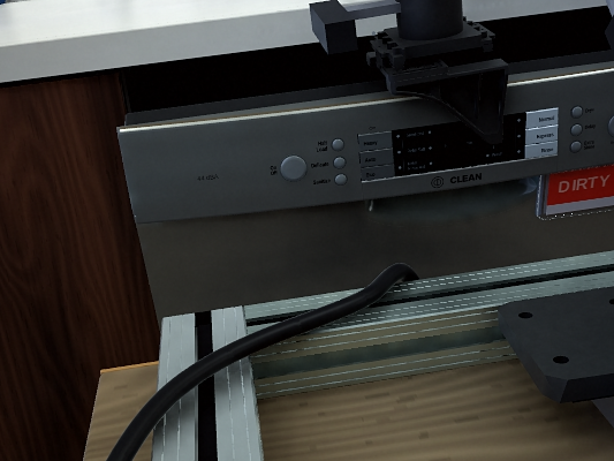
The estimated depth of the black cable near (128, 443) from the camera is 32 centimeters.
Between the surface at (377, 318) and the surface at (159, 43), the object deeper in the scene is the surface at (159, 43).
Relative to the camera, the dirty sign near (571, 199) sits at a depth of 84 centimeters.
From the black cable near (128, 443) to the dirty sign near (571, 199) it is 62 centimeters.
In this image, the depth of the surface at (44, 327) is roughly 99 centimeters.
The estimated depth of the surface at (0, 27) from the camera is 105 centimeters.
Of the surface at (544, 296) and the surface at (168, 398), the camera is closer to the surface at (168, 398).
